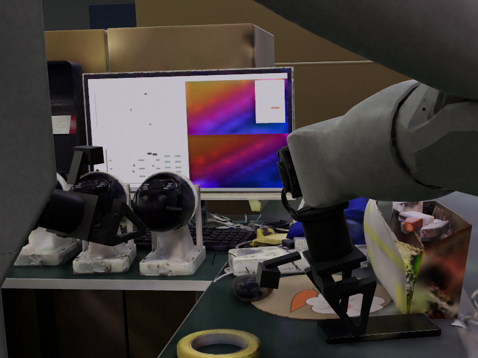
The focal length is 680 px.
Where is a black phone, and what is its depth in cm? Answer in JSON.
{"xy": [382, 324], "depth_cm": 92.0}
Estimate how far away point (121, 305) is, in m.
1.86
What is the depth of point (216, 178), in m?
1.53
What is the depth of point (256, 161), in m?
1.51
